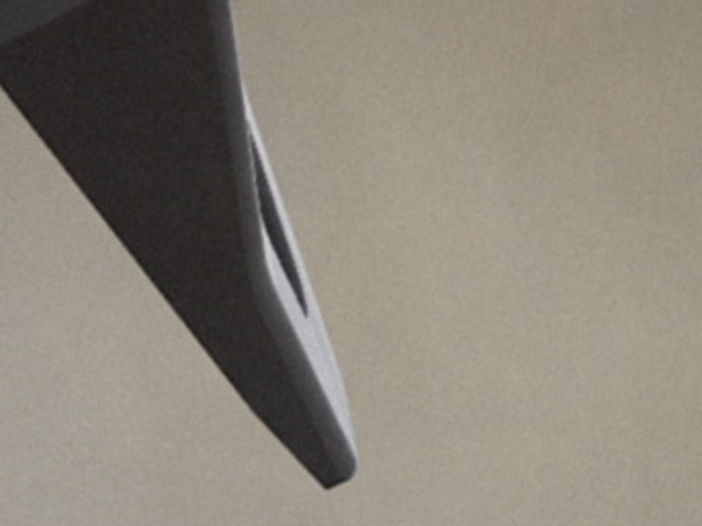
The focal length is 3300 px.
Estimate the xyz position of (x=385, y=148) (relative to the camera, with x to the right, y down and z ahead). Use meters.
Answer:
(0.008, -0.026, 0.750)

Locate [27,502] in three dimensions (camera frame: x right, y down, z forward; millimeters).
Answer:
(-79, 59, 811)

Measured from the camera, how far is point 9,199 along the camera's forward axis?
765mm

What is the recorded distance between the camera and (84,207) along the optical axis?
76.5cm

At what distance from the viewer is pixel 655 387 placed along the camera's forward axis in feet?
2.55

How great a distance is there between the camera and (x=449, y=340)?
775 mm

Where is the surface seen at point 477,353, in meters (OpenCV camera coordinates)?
(0.030, 0.021, 0.776)

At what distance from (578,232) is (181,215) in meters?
0.50

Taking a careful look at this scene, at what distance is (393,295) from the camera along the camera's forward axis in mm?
770

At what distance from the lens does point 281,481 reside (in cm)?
80.1

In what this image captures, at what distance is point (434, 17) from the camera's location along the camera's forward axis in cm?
73.1

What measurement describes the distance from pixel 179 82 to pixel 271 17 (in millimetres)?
485

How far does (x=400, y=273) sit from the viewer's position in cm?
76.7

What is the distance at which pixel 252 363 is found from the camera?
0.28 metres
